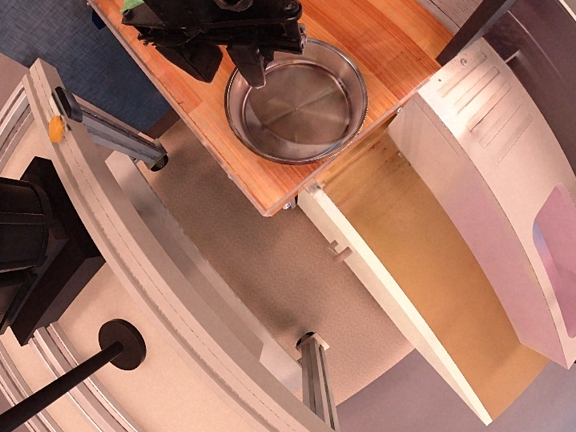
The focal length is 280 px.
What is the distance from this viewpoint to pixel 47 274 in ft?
0.701

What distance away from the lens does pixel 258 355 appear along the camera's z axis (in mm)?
459

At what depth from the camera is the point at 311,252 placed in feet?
2.344

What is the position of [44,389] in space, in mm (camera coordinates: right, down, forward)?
(-185, 133, 128)

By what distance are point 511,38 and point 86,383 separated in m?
0.576

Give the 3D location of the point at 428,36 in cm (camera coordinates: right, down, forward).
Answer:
(13.1, -16.5, 20.2)

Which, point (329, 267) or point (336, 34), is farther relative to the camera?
point (329, 267)

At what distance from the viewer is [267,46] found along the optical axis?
118 millimetres

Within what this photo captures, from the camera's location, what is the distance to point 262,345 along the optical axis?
50.6 cm

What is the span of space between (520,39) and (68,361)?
0.580m

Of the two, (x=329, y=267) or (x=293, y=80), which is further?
(x=329, y=267)

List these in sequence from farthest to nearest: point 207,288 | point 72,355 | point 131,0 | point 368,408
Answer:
1. point 368,408
2. point 207,288
3. point 72,355
4. point 131,0

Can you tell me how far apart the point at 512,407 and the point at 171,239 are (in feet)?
4.348

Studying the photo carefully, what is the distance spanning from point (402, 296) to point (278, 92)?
0.232 m

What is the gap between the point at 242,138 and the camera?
176 mm

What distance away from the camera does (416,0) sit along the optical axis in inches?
7.97

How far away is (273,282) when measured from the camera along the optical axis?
0.716 m

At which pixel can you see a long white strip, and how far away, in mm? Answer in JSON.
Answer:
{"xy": [388, 288], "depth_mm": 275}
